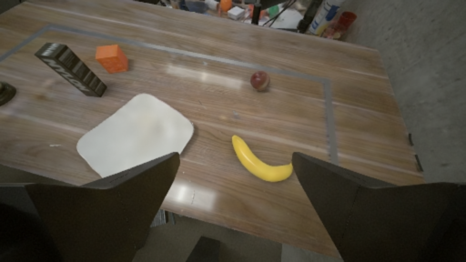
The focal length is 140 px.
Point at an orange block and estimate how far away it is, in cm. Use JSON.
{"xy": [112, 53], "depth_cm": 40.3}
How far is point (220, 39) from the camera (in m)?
0.545
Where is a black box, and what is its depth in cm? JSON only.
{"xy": [74, 75], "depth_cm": 32.4}
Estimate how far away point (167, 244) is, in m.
0.966
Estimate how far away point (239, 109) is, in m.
0.408
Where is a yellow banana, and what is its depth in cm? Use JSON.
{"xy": [280, 170], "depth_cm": 30.7}
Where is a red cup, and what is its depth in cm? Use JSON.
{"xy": [348, 22], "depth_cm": 72.7}
